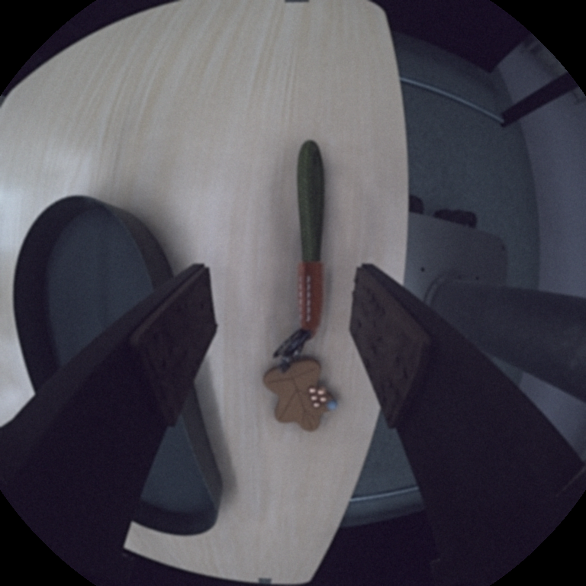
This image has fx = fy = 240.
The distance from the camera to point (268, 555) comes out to 0.17 m.
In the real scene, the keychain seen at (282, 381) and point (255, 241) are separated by 0.08 m, point to point.
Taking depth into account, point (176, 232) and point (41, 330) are 0.16 m apart.
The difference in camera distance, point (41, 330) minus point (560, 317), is -0.07 m.
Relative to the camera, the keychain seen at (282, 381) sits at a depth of 0.14 m.
